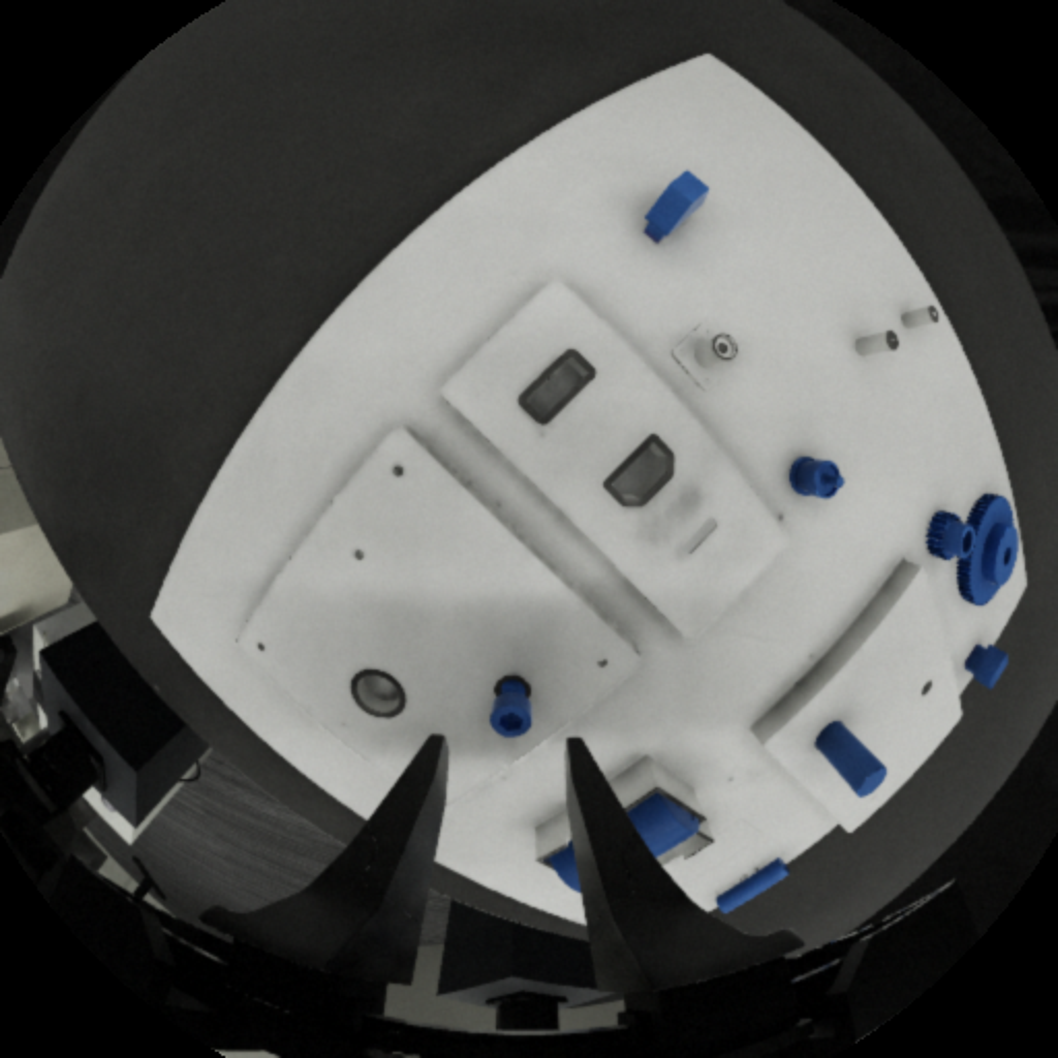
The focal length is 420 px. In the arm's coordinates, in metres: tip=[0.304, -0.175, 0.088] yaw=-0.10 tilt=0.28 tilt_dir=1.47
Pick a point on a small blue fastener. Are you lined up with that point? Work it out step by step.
Small blue fastener: at (519, 720)
Going straight down, the gripper lands at: (508, 714)
Offset right in the picture ≈ 0.003 m
Offset up in the picture ≈ -0.002 m
Picture right, in the arm's axes = (cos(yaw), sin(yaw)) = (cos(-0.10), sin(-0.10)) = (0.995, -0.100)
Picture up, in the arm's axes = (-sin(yaw), cos(yaw)) = (0.100, 0.995)
Move = offset right · picture right + offset up · picture up = 0.003 · (0.995, -0.100) + (-0.002) · (0.100, 0.995) = (0.003, -0.002) m
Goal = tip + move = (0.304, -0.175) + (0.003, -0.002) = (0.307, -0.177) m
Distance to move = √(0.003² + (-0.002)²) = 0.004 m
Lined up (within 0.02 m)? 0.004 < 0.02, so yes
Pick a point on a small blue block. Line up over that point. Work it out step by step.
Small blue block: at (678, 197)
Going straight down, the gripper lands at: (508, 714)
Offset right in the picture ≈ 0.049 m
Offset up in the picture ≈ 0.159 m
Picture right, in the arm's axes = (cos(yaw), sin(yaw)) = (cos(-0.10), sin(-0.10)) = (0.995, -0.100)
Picture up, in the arm's axes = (-sin(yaw), cos(yaw)) = (0.100, 0.995)
Move = offset right · picture right + offset up · picture up = 0.049 · (0.995, -0.100) + 0.159 · (0.100, 0.995) = (0.065, 0.153) m
Goal = tip + move = (0.304, -0.175) + (0.065, 0.153) = (0.369, -0.022) m
Distance to move = √(0.065² + 0.153²) = 0.166 m
Already lined up (within 0.02 m)? 0.166 ≥ 0.02, so no
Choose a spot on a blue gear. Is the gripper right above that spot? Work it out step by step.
Blue gear: at (955, 540)
Going straight down, the gripper lands at: (508, 714)
Offset right in the picture ≈ 0.197 m
Offset up in the picture ≈ 0.054 m
Picture right, in the arm's axes = (cos(yaw), sin(yaw)) = (cos(-0.10), sin(-0.10)) = (0.995, -0.100)
Picture up, in the arm's axes = (-sin(yaw), cos(yaw)) = (0.100, 0.995)
Move = offset right · picture right + offset up · picture up = 0.197 · (0.995, -0.100) + 0.054 · (0.100, 0.995) = (0.201, 0.034) m
Goal = tip + move = (0.304, -0.175) + (0.201, 0.034) = (0.505, -0.141) m
Distance to move = √(0.201² + 0.034²) = 0.204 m
Lined up (within 0.02 m)? 0.204 ≥ 0.02, so no
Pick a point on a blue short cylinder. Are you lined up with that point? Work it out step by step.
Blue short cylinder: at (825, 480)
Going straight down, the gripper lands at: (508, 714)
Offset right in the picture ≈ 0.105 m
Offset up in the picture ≈ 0.075 m
Picture right, in the arm's axes = (cos(yaw), sin(yaw)) = (cos(-0.10), sin(-0.10)) = (0.995, -0.100)
Picture up, in the arm's axes = (-sin(yaw), cos(yaw)) = (0.100, 0.995)
Move = offset right · picture right + offset up · picture up = 0.105 · (0.995, -0.100) + 0.075 · (0.100, 0.995) = (0.112, 0.064) m
Goal = tip + move = (0.304, -0.175) + (0.112, 0.064) = (0.416, -0.111) m
Distance to move = √(0.112² + 0.064²) = 0.129 m
Lined up (within 0.02 m)? 0.129 ≥ 0.02, so no
